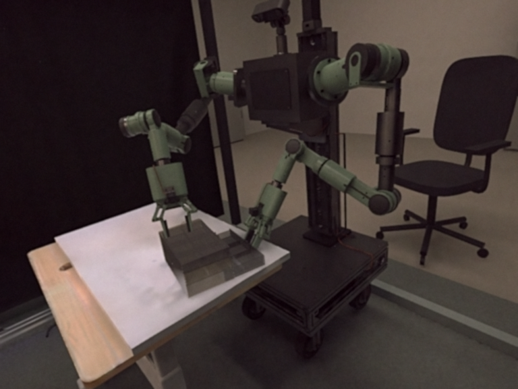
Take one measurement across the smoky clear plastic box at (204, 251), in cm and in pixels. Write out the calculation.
Real size ~ 24.4 cm
Edge pixels: (169, 266), (240, 236)
Apparent size = sqrt((240 - 169)**2 + (266 - 236)**2) = 77 px
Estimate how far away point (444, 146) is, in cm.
210.4
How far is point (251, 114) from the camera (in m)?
1.282
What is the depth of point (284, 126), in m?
1.330
